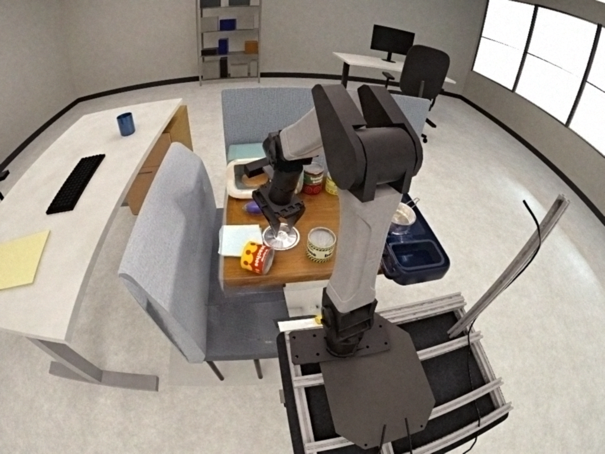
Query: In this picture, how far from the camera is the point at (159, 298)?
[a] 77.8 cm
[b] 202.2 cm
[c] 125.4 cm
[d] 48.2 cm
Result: d
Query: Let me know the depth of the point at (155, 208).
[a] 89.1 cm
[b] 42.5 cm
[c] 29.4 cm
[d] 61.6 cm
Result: d
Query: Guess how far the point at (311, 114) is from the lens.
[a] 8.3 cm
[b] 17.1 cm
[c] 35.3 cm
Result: c
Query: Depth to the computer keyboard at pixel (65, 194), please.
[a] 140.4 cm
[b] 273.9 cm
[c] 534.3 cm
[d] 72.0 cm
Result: d
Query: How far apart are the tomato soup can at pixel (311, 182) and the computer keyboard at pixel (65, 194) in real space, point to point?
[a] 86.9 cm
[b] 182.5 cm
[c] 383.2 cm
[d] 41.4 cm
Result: a
